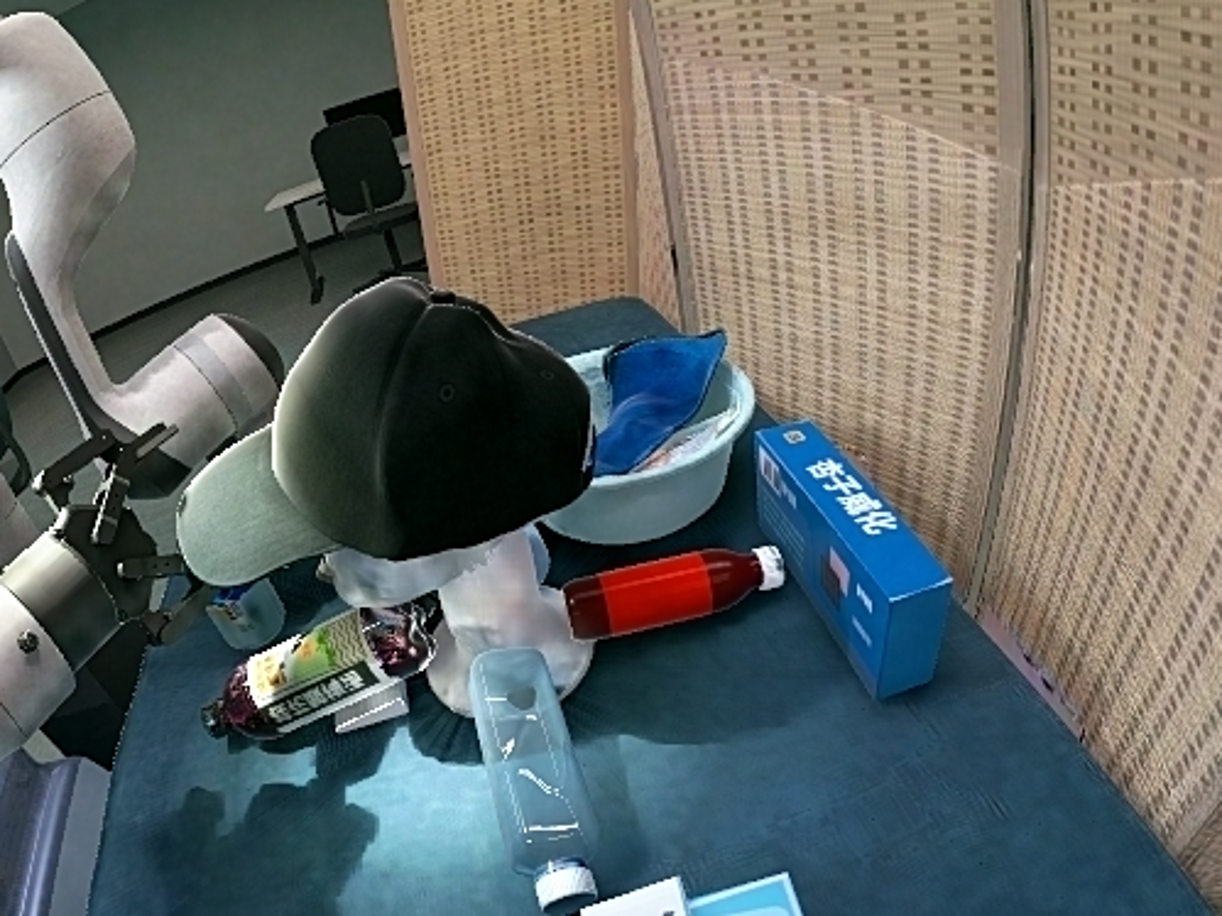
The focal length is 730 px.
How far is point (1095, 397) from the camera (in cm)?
48.4
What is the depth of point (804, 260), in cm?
78.1
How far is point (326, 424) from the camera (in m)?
0.369
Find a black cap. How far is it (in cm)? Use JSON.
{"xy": [417, 375], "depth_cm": 35.7}
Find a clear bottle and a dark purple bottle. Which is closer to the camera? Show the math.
Clear bottle: at (532, 716), depth ≈ 44.3 cm
Dark purple bottle: at (285, 682), depth ≈ 50.4 cm
Compare the depths: 44.3 < 50.4
Answer: clear bottle
